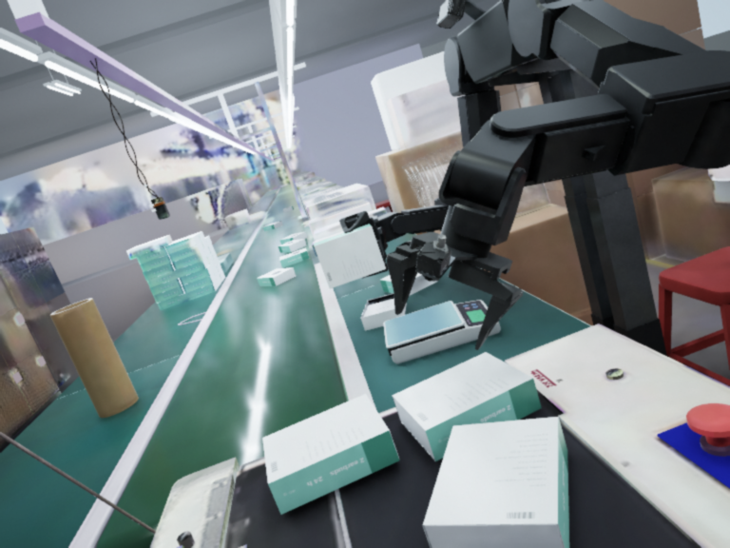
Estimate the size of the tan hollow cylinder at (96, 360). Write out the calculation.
Real size ≈ 26.6 cm
Opposite edges: (70, 305), (121, 410)
Apparent size = √((121 − 70)² + (410 − 305)²) = 117 px
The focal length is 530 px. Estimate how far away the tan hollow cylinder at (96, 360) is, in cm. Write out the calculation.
Distance = focal length × real size / apparent size = 530 × 26.6 / 117 = 120.5 cm
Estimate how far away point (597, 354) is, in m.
0.61
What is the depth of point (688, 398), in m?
0.49
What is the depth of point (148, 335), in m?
1.90
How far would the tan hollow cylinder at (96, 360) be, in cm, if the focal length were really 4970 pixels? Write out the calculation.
Distance = focal length × real size / apparent size = 4970 × 26.6 / 117 = 1129.9 cm
